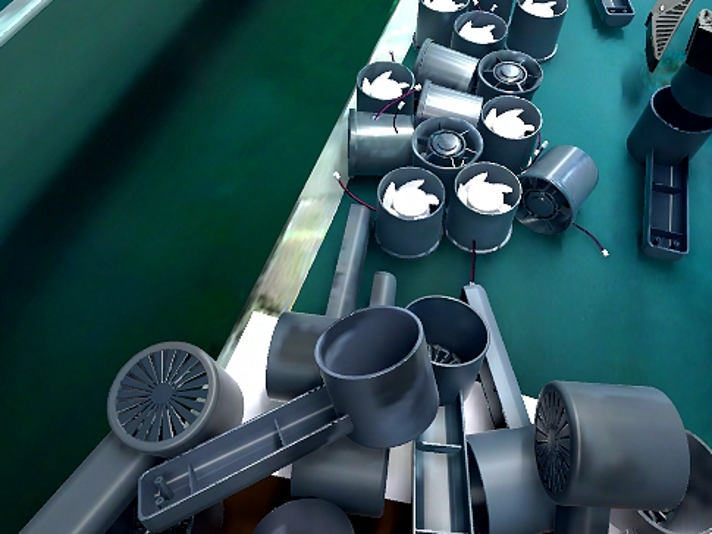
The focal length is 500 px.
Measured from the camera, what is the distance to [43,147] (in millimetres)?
513

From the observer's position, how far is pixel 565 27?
1.890ft

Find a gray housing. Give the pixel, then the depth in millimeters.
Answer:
(665, 213), 426 millimeters

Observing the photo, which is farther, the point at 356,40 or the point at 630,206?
the point at 356,40

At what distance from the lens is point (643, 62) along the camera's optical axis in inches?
21.32

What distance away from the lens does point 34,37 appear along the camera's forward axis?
60.2 centimetres

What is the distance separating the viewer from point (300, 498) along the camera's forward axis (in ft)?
0.962

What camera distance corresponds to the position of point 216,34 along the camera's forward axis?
1.958 ft

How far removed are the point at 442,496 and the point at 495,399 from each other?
87 millimetres

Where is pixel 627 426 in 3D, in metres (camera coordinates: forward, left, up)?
(0.232, -0.129, -0.075)

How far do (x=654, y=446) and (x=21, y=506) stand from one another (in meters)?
0.387

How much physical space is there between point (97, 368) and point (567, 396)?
0.336m

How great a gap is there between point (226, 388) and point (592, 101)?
459 mm

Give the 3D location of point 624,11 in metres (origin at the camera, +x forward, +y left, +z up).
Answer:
(0.549, -0.305, 0.291)

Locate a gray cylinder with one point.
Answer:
(392, 147)

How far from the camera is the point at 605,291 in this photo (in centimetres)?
40.2

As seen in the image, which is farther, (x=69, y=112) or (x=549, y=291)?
(x=69, y=112)

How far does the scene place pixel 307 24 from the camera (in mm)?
603

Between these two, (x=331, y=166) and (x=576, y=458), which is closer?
(x=576, y=458)
